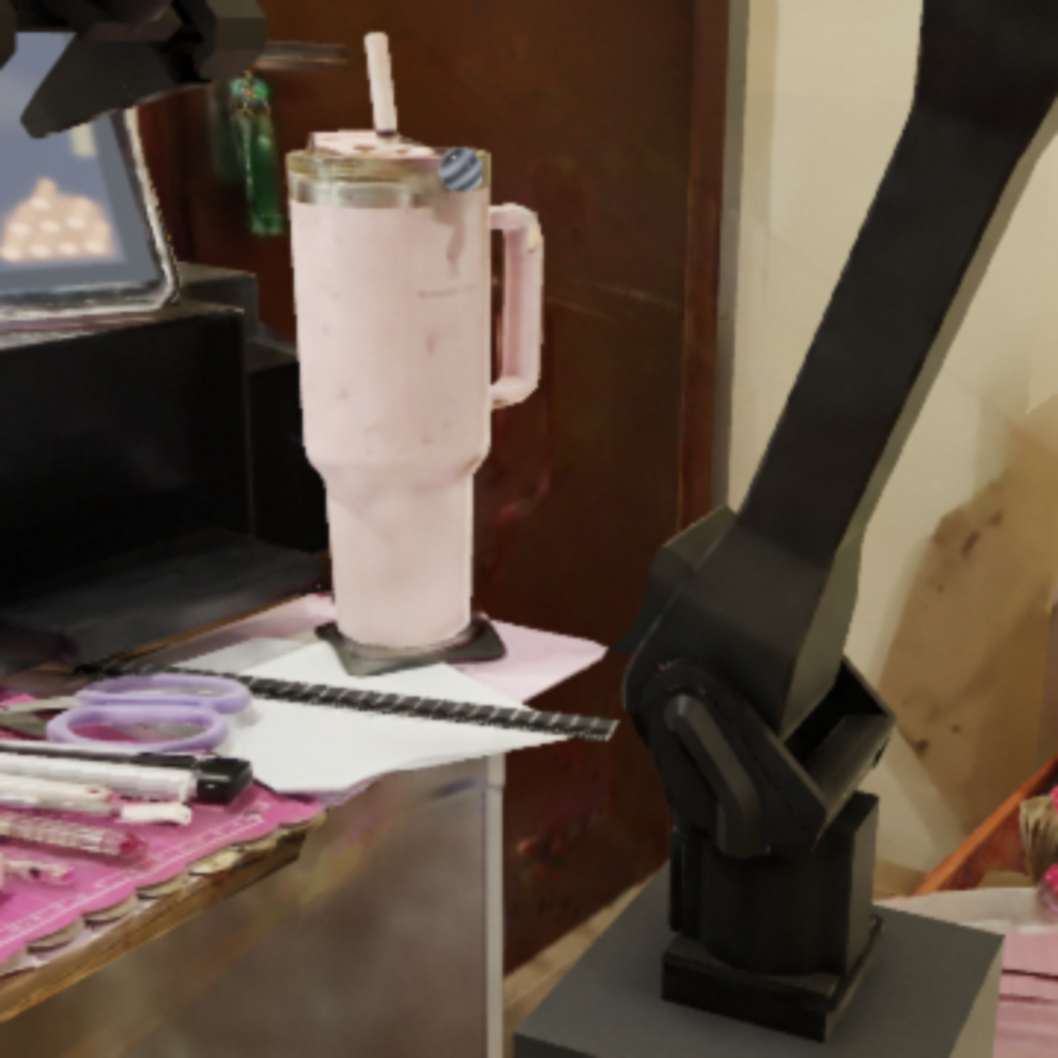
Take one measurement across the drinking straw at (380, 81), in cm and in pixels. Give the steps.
True size: about 5.4 cm
Edges: (375, 35), (388, 146)
Size in pixels = sqrt((388 - 375)^2 + (146 - 35)^2) = 112 px
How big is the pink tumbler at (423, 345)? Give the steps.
True size: about 25.8 cm
Edges: (409, 138), (443, 640)
Size in pixels = sqrt((443 - 409)^2 + (640 - 138)^2) = 503 px
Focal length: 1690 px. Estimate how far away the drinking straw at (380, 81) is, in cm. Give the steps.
Depth = focal length * true size / size in pixels = 1690 * 5.4 / 112 = 81.5 cm
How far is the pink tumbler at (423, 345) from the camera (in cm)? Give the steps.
Depth = focal length * true size / size in pixels = 1690 * 25.8 / 503 = 86.7 cm
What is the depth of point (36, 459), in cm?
86.5
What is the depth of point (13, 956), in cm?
61.8
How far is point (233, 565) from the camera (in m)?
0.917
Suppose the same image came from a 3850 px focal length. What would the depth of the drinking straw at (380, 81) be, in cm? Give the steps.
Depth = focal length * true size / size in pixels = 3850 * 5.4 / 112 = 185.6 cm
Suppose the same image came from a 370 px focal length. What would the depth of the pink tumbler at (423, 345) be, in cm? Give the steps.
Depth = focal length * true size / size in pixels = 370 * 25.8 / 503 = 19.0 cm
